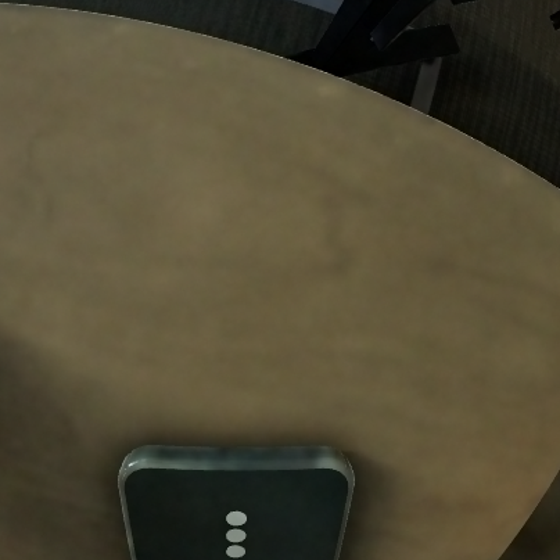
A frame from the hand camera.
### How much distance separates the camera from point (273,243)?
Roughly 4.4 inches

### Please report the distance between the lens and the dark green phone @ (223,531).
Roughly 4.6 inches

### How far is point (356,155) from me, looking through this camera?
Roughly 4.4 inches

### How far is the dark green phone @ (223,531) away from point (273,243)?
Roughly 3.6 inches

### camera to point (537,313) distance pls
Roughly 5.0 inches

